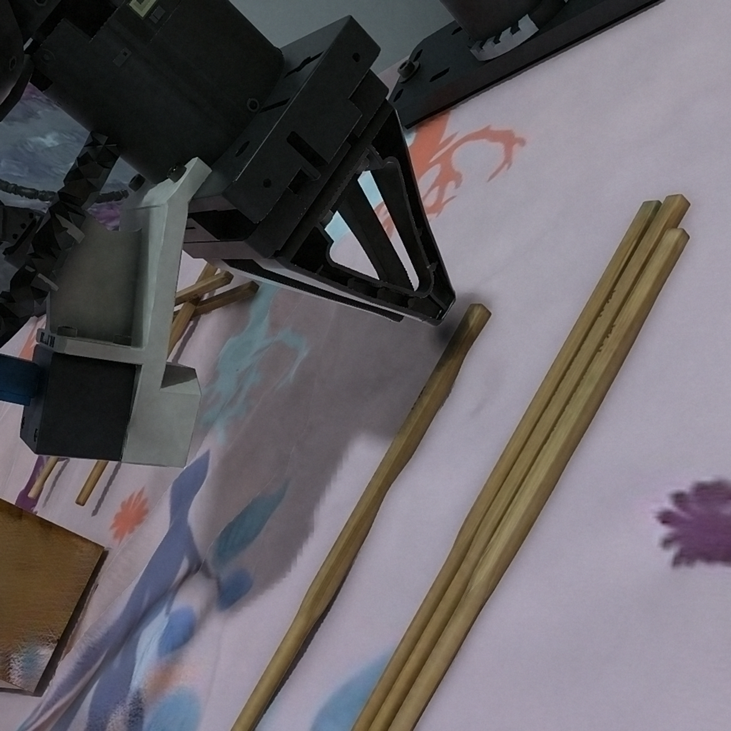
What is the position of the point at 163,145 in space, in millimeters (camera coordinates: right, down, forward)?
(-58, -63, 243)

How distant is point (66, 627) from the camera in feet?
1.484

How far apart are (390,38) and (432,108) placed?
5.412 feet

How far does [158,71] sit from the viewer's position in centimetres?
23.1

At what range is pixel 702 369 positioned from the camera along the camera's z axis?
0.776ft

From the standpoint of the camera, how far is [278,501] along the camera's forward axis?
363mm

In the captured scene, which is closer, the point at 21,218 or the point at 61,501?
the point at 61,501

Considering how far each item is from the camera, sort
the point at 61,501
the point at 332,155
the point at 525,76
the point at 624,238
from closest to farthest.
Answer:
1. the point at 332,155
2. the point at 624,238
3. the point at 525,76
4. the point at 61,501

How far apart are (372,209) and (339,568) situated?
0.426ft

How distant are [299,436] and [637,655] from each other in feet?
0.704

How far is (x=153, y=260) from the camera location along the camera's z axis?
0.244 metres

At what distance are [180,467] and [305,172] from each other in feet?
0.317

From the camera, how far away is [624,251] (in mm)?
282

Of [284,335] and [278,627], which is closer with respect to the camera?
[278,627]

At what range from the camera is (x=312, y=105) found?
22.9 cm

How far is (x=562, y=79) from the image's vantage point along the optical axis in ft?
1.286

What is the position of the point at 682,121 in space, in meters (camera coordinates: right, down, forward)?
(0.115, -0.089, 0.308)

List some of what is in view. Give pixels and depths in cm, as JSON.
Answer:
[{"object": "long thin wooden stick", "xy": [364, 519], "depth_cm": 30.3}]
